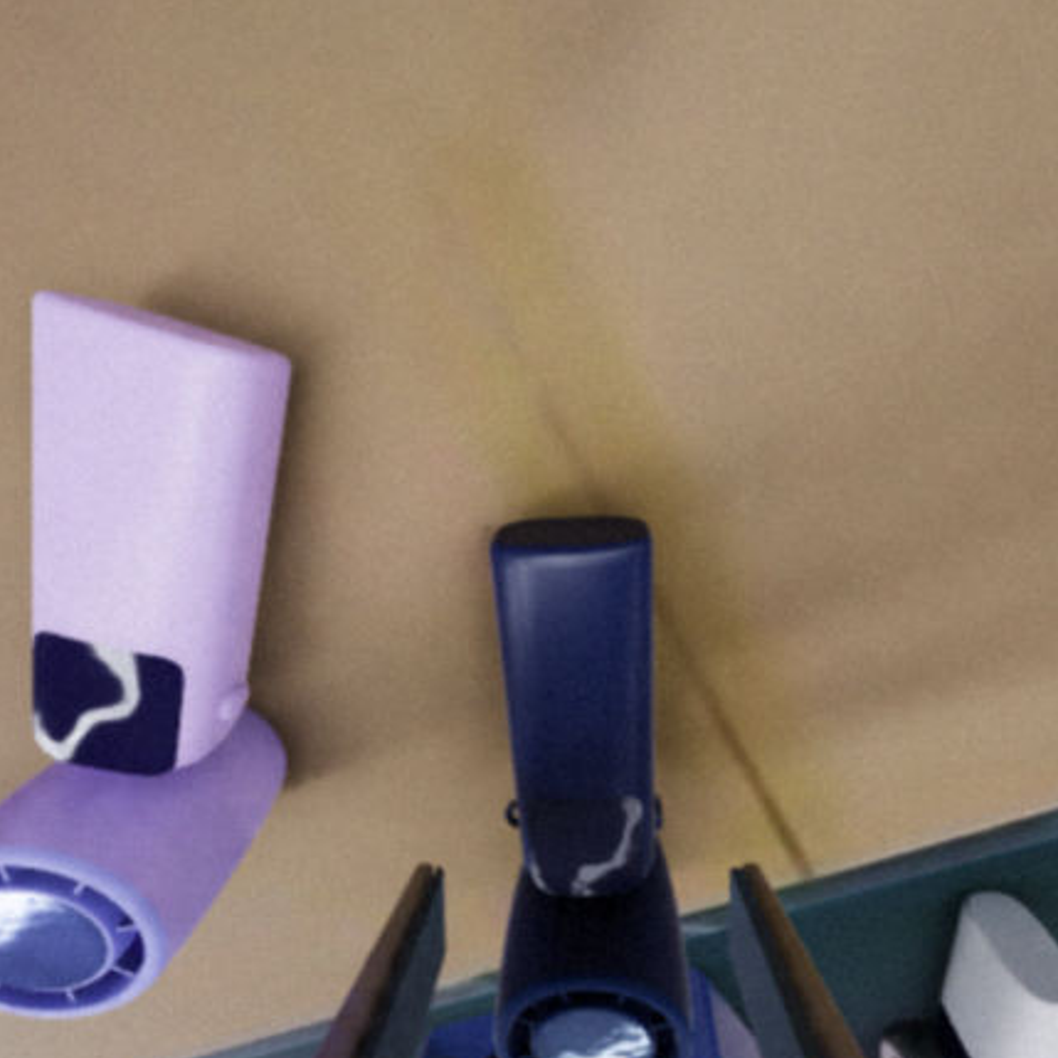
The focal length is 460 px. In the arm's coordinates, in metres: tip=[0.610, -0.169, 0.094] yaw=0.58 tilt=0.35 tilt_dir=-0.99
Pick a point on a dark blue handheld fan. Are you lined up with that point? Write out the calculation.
Dark blue handheld fan: at (595, 817)
Where the gripper would land: (587, 849)
Gap right in the picture ≈ 0.002 m
Gap up in the picture ≈ 0.011 m
Picture right, in the arm's axes = (cos(yaw), sin(yaw)) = (cos(0.58), sin(0.58)) = (0.836, 0.548)
Picture up, in the arm's axes = (-sin(yaw), cos(yaw)) = (-0.548, 0.836)
Move = gap right × picture right + gap up × picture up = 0.002 × (0.836, 0.548) + 0.011 × (-0.548, 0.836) = (-0.004, 0.010) m
Goal = tip + move = (0.610, -0.169) + (-0.004, 0.010) = (0.606, -0.159) m
Length of the move = √((-0.004)² + 0.010²) = 0.011 m
Lined up (within 0.02 m)? 0.011 < 0.02, so yes
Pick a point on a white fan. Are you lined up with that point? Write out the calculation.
White fan: at (1002, 1046)
Where the gripper would land: (587, 849)
Gap right in the picture ≈ 0.162 m
Gap up in the picture ≈ -0.132 m
Picture right, in the arm's axes = (cos(yaw), sin(yaw)) = (cos(0.58), sin(0.58)) = (0.836, 0.548)
Picture up, in the arm's axes = (-sin(yaw), cos(yaw)) = (-0.548, 0.836)
Move = gap right × picture right + gap up × picture up = 0.162 × (0.836, 0.548) + (-0.132) × (-0.548, 0.836) = (0.208, -0.022) m
Goal = tip + move = (0.610, -0.169) + (0.208, -0.022) = (0.818, -0.191) m
Length of the move = √(0.208² + (-0.022)²) = 0.209 m
Lined up (within 0.02 m)? 0.209 ≥ 0.02, so no
